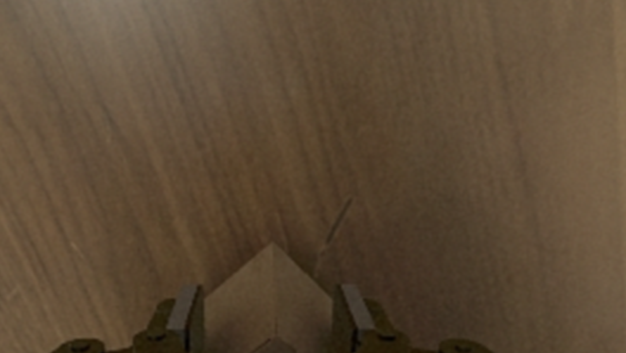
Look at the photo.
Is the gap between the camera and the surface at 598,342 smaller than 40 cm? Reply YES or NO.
YES
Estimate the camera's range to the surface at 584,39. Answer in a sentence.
It's 23.0 cm away.
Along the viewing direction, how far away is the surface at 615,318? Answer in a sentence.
It's about 26.9 cm away.
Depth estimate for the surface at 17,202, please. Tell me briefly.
Approximately 22.9 cm.
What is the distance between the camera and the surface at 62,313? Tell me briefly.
Depth: 24.5 cm.
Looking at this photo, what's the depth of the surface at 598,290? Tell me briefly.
Roughly 26.4 cm from the viewpoint.
